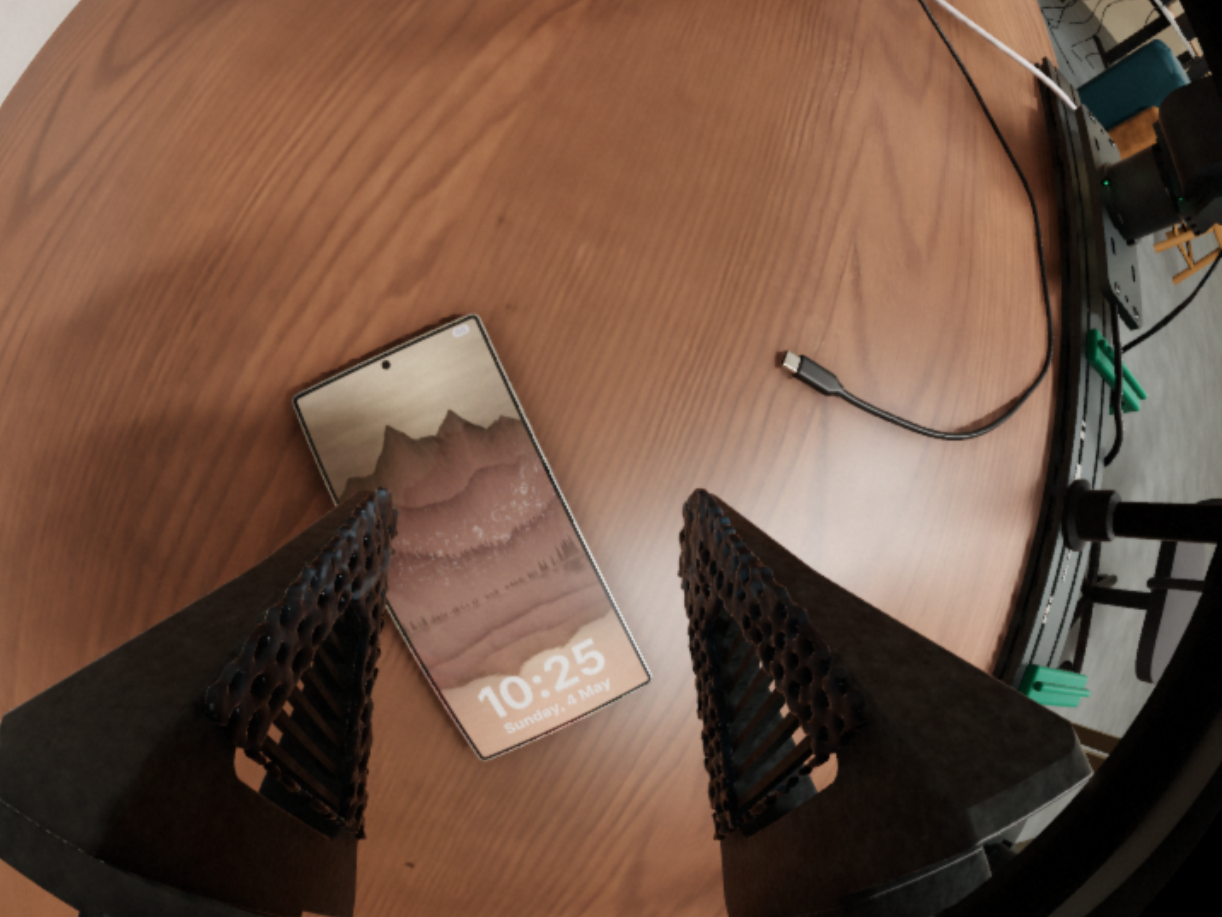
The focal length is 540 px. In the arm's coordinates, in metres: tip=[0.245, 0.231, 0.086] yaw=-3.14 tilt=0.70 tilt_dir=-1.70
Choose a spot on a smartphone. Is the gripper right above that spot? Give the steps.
Smartphone: pixel (504, 569)
Spot straight below the gripper: (509, 486)
Error right in the picture ≈ -0.002 m
Error up in the picture ≈ -0.031 m
Picture right, in the arm's axes = (cos(yaw), sin(yaw)) = (cos(-3.14), sin(-3.14)) = (-1.000, -0.002)
Picture up, in the arm's axes = (-sin(yaw), cos(yaw)) = (0.002, -1.000)
Move = error right · picture right + error up · picture up = -0.002 · (-1.000, -0.002) + (-0.031) · (0.002, -1.000) = (0.002, 0.031) m
Target = tip + move = (0.245, 0.231) + (0.002, 0.031) = (0.247, 0.262) m
Distance to move = √(0.002² + 0.031²) = 0.031 m
Lined up (within 0.02 m)? 0.031 ≥ 0.02, so no
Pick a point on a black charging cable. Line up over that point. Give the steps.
Black charging cable: pixel (864, 407)
Spot straight below the gripper: (509, 486)
Error right in the picture ≈ 0.164 m
Error up in the picture ≈ 0.031 m
Picture right, in the arm's axes = (cos(yaw), sin(yaw)) = (cos(-3.14), sin(-3.14)) = (-1.000, -0.002)
Picture up, in the arm's axes = (-sin(yaw), cos(yaw)) = (0.002, -1.000)
Move = error right · picture right + error up · picture up = 0.164 · (-1.000, -0.002) + 0.031 · (0.002, -1.000) = (-0.164, -0.031) m
Target = tip + move = (0.245, 0.231) + (-0.164, -0.031) = (0.081, 0.200) m
Distance to move = √((-0.164)² + (-0.031)²) = 0.167 m
Lined up before moving (within 0.02 m)? 0.167 ≥ 0.02, so no
